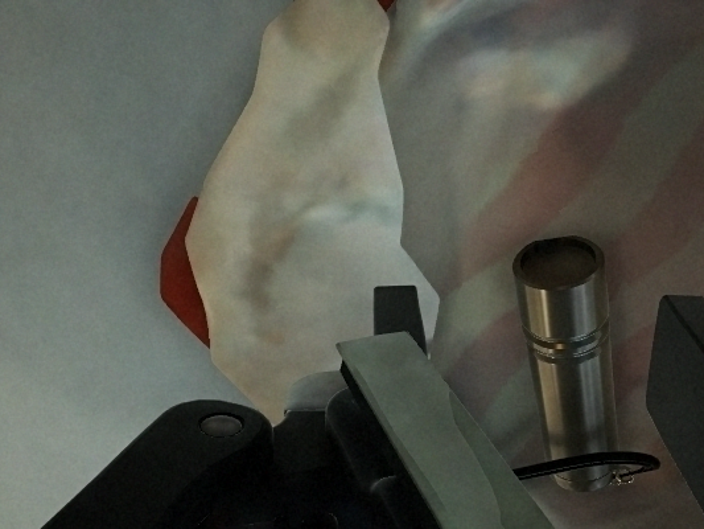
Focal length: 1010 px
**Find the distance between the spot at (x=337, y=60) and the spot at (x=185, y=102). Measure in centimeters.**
About 8.5 centimetres.

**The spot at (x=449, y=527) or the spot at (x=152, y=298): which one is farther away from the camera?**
The spot at (x=152, y=298).

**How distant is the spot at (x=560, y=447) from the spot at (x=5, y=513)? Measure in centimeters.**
About 21.8 centimetres.

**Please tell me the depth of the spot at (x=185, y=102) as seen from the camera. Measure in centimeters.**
About 29.0 centimetres.

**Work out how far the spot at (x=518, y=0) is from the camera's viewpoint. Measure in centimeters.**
About 24.9 centimetres.

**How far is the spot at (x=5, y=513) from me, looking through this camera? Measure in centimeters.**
About 39.8 centimetres.

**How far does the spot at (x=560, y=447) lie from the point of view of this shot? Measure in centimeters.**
About 32.5 centimetres.

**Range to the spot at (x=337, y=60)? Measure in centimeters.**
About 21.7 centimetres.

